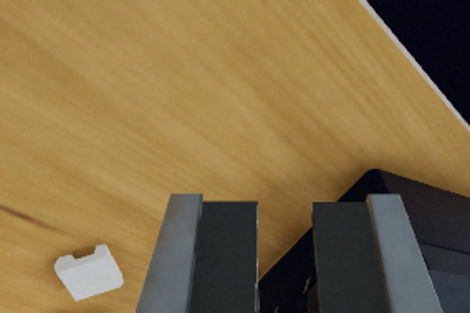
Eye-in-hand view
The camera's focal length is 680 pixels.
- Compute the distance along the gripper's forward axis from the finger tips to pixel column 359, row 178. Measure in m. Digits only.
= 0.140
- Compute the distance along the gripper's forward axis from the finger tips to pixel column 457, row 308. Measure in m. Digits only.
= 0.106
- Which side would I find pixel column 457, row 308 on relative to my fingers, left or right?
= right
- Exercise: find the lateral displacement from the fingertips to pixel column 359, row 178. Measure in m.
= right by 0.033
